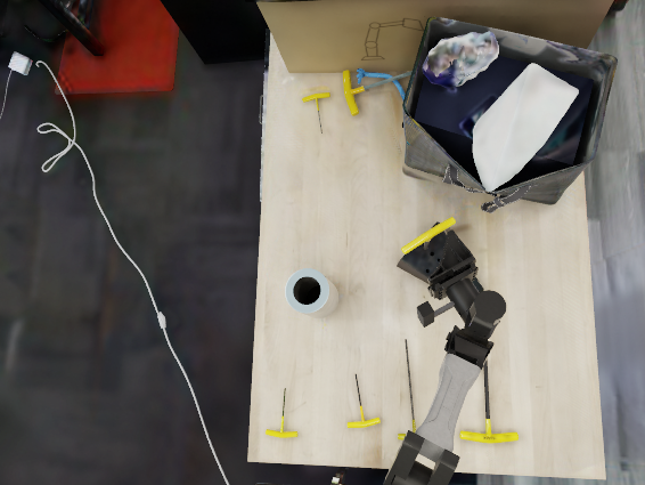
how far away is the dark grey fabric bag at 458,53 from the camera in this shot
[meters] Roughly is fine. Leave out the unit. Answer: 1.1
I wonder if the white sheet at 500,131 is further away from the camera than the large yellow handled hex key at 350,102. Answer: no
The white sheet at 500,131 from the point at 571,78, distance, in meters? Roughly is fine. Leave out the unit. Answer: 0.2
